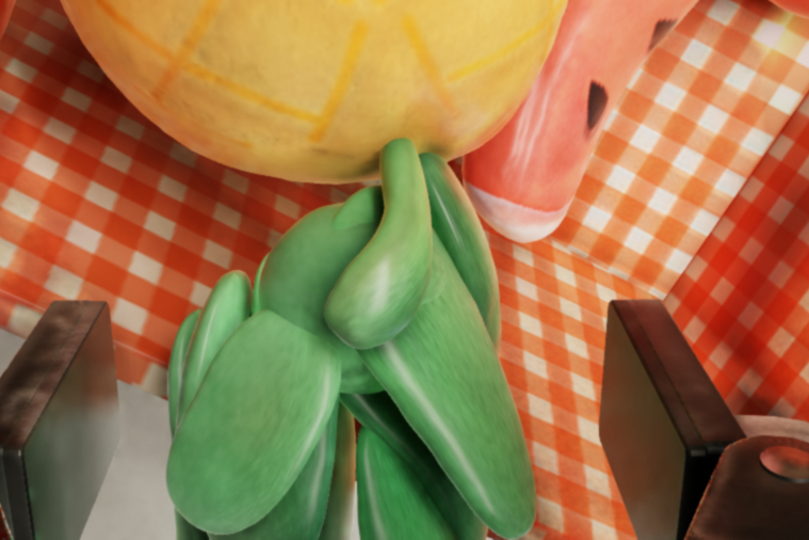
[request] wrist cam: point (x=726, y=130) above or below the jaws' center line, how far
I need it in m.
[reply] Moving 0.007 m up aligns it.
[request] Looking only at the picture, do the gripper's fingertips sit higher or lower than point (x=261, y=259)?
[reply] In the picture, the gripper's fingertips appear lower than point (x=261, y=259).
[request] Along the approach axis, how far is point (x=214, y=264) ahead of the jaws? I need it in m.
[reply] Estimated 0.032 m.
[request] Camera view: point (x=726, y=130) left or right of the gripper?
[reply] Confirmed: right.
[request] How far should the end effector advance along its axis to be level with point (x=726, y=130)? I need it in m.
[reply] Point (x=726, y=130): 0.090 m.
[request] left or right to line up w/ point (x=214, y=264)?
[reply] Looks like left.
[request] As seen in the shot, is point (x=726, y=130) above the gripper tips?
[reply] Yes.
